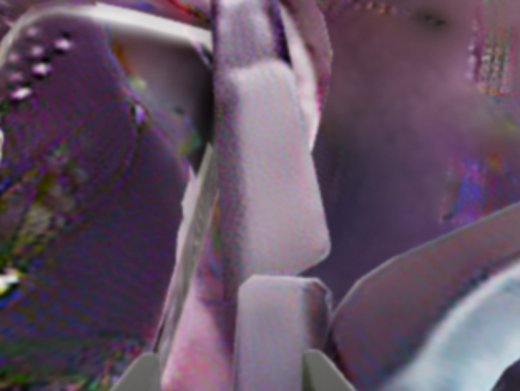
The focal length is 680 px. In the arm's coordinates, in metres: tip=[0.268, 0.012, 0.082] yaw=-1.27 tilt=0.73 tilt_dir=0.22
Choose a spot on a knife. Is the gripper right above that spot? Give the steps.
Knife: pixel (256, 260)
Going straight down, the gripper lands at: (218, 376)
Error right in the picture ≈ 0.008 m
Error up in the picture ≈ 0.024 m
Picture right, in the arm's axes = (cos(yaw), sin(yaw)) = (cos(-1.27), sin(-1.27)) = (0.296, -0.955)
Picture up, in the arm's axes = (-sin(yaw), cos(yaw)) = (0.955, 0.296)
Move = error right × picture right + error up × picture up = 0.008 × (0.296, -0.955) + 0.024 × (0.955, 0.296) = (0.025, -0.001) m
Target = tip + move = (0.268, 0.012) + (0.025, -0.001) = (0.293, 0.011) m
Distance to move = √(0.025² + (-0.001)²) = 0.025 m
Lined up (within 0.02 m)? 0.025 ≥ 0.02, so no
